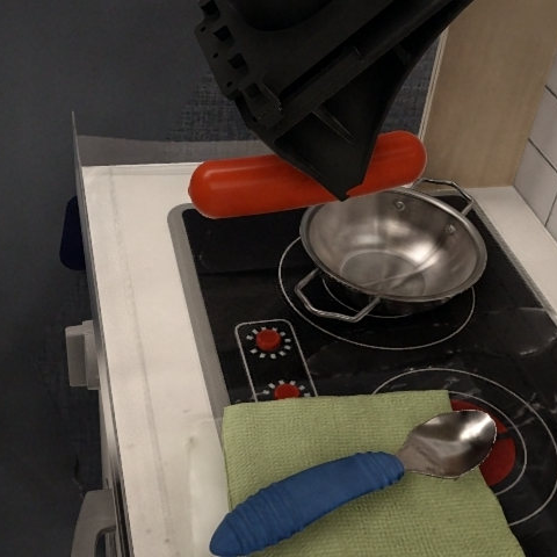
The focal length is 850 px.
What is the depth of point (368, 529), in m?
0.330
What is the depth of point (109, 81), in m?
0.571
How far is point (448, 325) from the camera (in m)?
0.441
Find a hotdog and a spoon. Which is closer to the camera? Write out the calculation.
Hotdog: at (263, 187), depth ≈ 37.6 cm
Spoon: at (291, 508), depth ≈ 31.9 cm
Comparison: 31.9 < 37.6
Closer: spoon
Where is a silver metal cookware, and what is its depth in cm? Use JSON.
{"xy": [385, 266], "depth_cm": 47.0}
